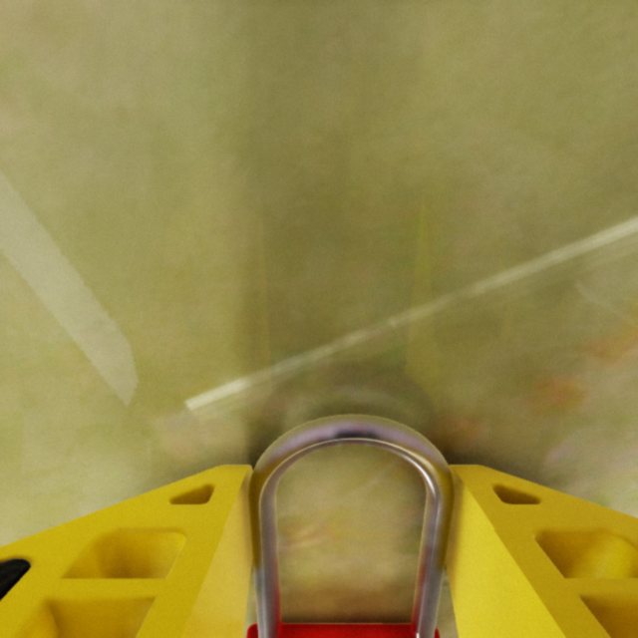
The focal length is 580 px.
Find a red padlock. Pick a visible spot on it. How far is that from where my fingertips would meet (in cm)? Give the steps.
Where the fingertips would meet: pixel (348, 490), depth ~ 9.4 cm
Red padlock: pixel (271, 462), depth ~ 8.1 cm
Forward = object depth - fingertip depth = 8.1 - 9.4 = -1.3 cm
Right of the fingertips ~ -1.1 cm
Down from the fingertips ~ -0.8 cm
Straight-line distance = sqrt(forward**2 + right**2 + down**2) = sqrt((-1.3)**2 + (-1.1)**2 + (-0.8)**2) = 1.9 cm
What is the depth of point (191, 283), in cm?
7.6
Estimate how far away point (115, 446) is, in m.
0.091
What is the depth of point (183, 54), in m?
0.061
